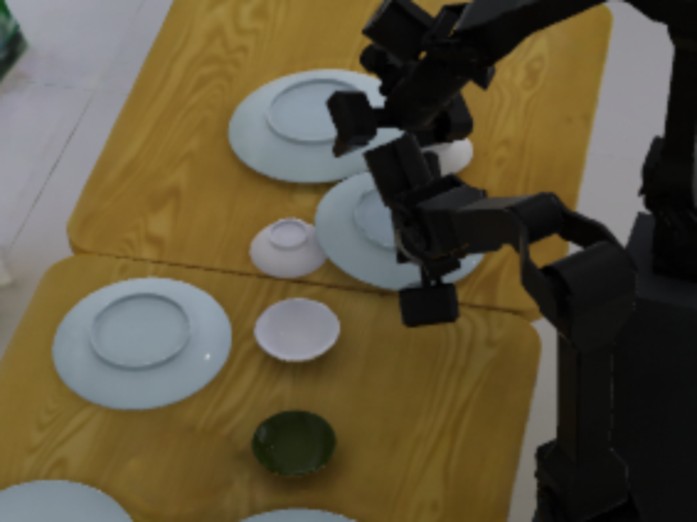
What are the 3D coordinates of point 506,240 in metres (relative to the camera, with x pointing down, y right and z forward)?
(-0.019, 0.142, 1.683)

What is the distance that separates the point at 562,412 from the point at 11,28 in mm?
2240

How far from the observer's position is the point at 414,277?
212.9cm

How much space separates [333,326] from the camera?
2.069 metres

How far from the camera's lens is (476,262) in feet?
7.098

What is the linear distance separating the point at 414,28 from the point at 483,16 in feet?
0.289

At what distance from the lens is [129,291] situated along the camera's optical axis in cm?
213.6

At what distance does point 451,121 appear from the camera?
85.53 inches

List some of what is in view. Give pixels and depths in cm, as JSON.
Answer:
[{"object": "upright green bowl", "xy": [282, 444], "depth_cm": 197.0}, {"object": "upright white bowl", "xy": [318, 323], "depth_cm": 208.6}]

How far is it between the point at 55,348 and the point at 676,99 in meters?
0.741

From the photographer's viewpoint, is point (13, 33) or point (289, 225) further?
point (13, 33)

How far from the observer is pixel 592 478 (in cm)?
174.6

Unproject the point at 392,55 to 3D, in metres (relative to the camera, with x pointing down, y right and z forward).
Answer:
(-0.230, 0.049, 2.071)

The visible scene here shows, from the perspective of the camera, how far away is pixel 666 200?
6.733ft

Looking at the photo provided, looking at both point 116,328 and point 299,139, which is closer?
point 116,328

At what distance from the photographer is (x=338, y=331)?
2.058 m

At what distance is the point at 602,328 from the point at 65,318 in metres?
0.741
